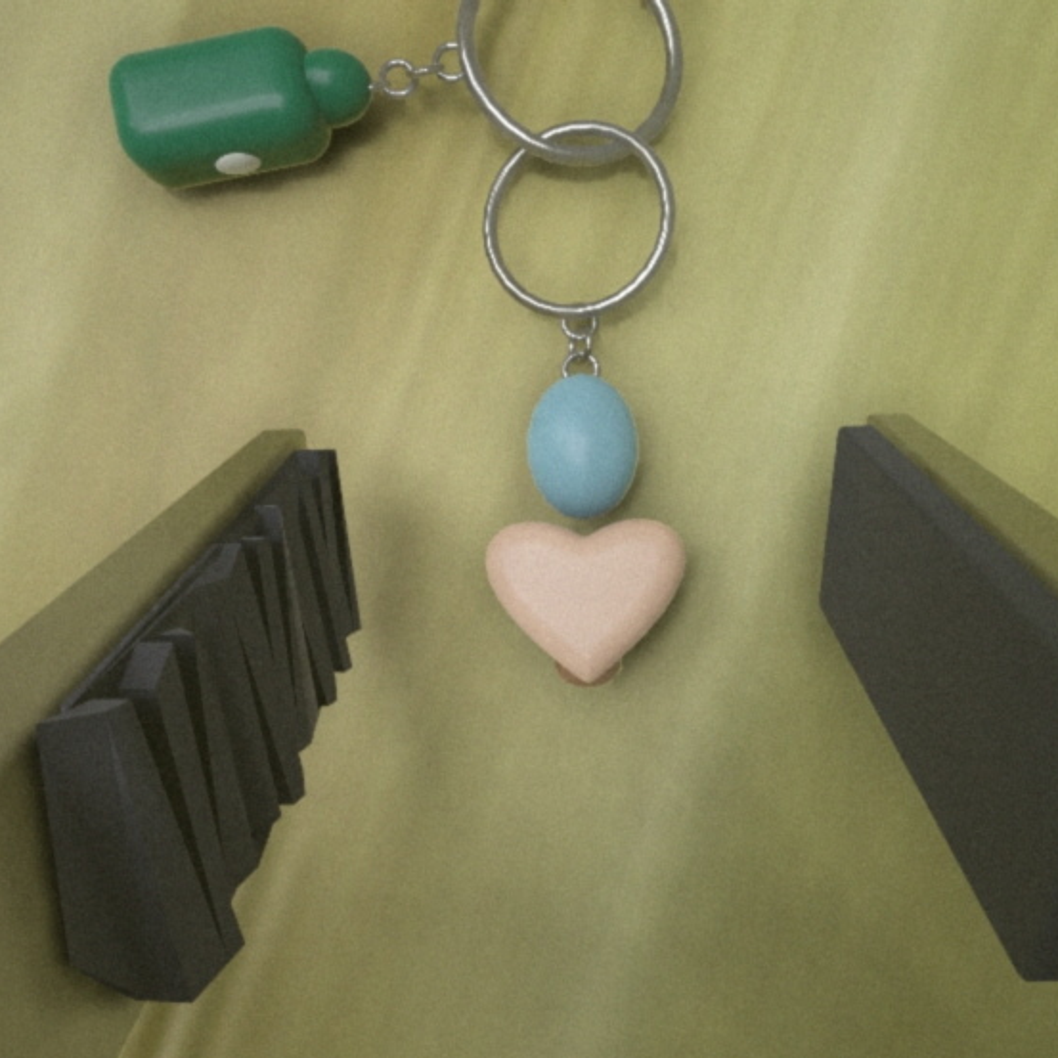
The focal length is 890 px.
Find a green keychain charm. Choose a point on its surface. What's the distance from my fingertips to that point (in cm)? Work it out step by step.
Where the fingertips would meet: pixel (589, 525), depth ≈ 8.7 cm
Green keychain charm: pixel (242, 94), depth ≈ 9.7 cm
Forward = object depth - fingertip depth = 9.7 - 8.7 = 1.0 cm
Right of the fingertips ≈ -3.8 cm
Down from the fingertips ≈ -4.8 cm
Distance = √(forward² + right² + down²) = √(1.0² + (-3.8)² + (-4.8)²) = 6.2 cm
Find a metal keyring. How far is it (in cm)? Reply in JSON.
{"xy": [465, 29], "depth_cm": 10.1}
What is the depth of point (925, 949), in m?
0.108
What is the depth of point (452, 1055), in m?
0.108
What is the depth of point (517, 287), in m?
0.106
